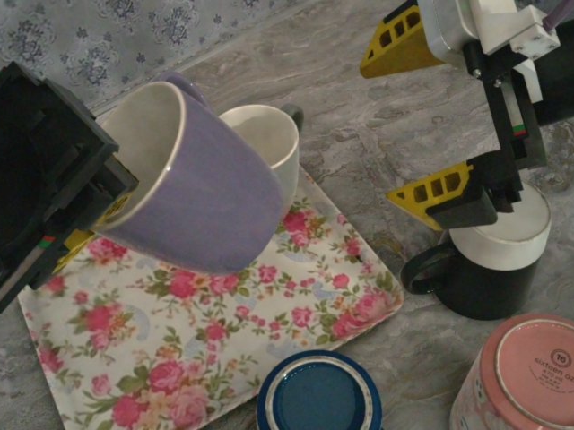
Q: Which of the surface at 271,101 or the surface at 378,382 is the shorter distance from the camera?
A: surface at 378,382
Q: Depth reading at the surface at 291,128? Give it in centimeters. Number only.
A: 53.3
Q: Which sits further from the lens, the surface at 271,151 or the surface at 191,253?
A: surface at 271,151
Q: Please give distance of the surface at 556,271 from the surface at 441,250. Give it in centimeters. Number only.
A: 13.4
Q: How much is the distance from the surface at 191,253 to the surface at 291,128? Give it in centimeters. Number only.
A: 24.3
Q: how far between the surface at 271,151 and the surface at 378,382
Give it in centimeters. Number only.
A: 23.3
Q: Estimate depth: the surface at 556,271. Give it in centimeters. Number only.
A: 54.8
